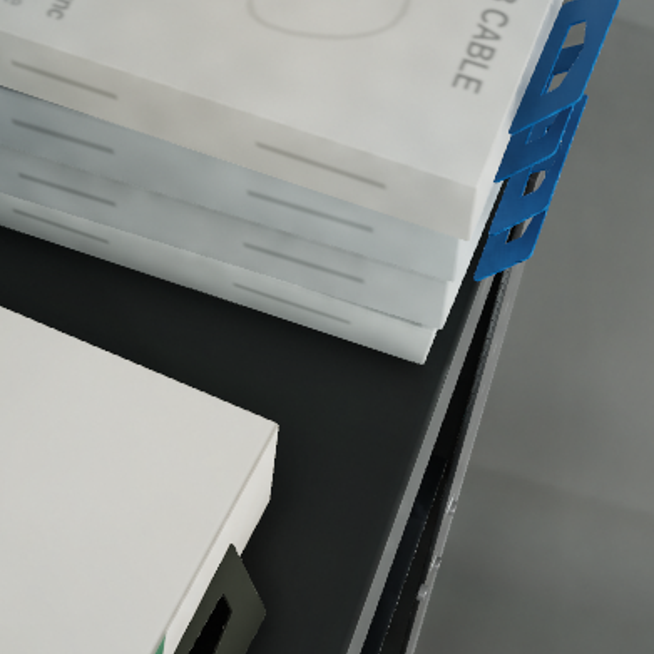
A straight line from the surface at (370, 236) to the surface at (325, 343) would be 4.9 cm long.
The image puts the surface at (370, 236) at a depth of 44.2 cm.
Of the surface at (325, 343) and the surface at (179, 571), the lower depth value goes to the surface at (179, 571).
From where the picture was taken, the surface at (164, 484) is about 40.5 cm away.
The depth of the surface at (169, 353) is 47.6 cm.
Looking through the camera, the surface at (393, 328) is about 47.0 cm away.
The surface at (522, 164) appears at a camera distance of 44.9 cm.
